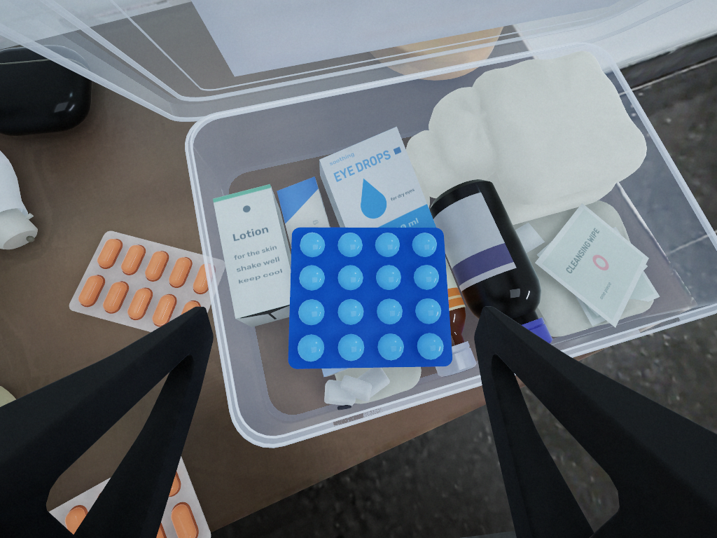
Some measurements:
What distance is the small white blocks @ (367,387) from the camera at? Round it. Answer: 16 cm.
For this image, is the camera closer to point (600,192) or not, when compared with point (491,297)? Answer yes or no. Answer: No.
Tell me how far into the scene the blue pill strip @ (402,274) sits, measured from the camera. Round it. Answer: 17 cm.
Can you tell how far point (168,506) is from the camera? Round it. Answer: 17 cm.
